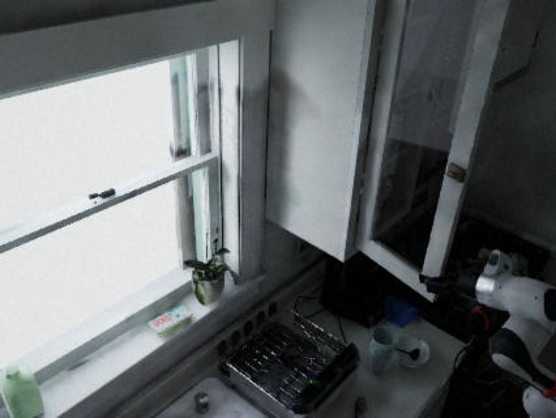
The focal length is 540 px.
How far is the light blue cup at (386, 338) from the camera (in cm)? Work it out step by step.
Actual size ≈ 8.7 cm
Edge pixels: (372, 338), (398, 338)
Size in the image = 398 − 372 = 26 px
Depth = focal length × actual size / size in the image = 540 × 8.7 / 26 = 180.7 cm
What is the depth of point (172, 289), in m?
1.658
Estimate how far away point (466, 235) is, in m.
2.469
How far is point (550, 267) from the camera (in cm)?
260.6
